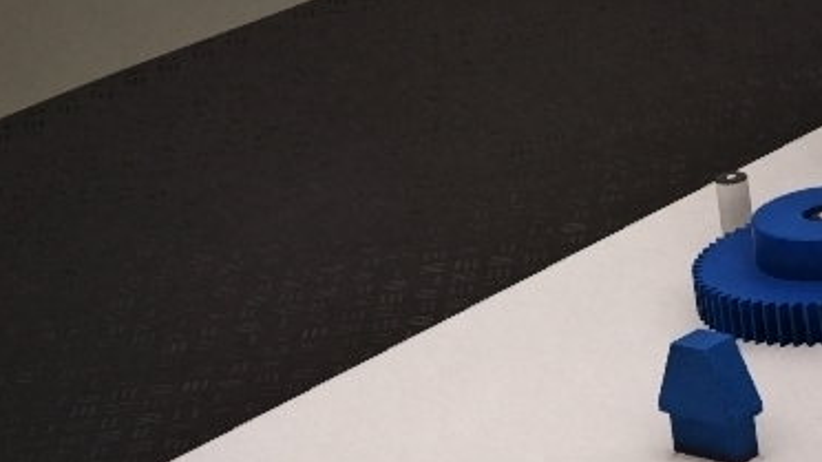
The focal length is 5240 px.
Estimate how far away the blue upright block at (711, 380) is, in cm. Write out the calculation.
Physical span: about 2.7 cm
Opposite edges: (707, 459), (714, 331)
Span in the image = sqrt((714 - 707)^2 + (459 - 331)^2) = 128 px
Depth = focal length * physical span / span in the image = 5240 * 2.7 / 128 = 110.5 cm
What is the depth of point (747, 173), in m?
1.262
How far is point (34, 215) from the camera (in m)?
1.325
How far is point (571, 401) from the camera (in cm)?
113.9
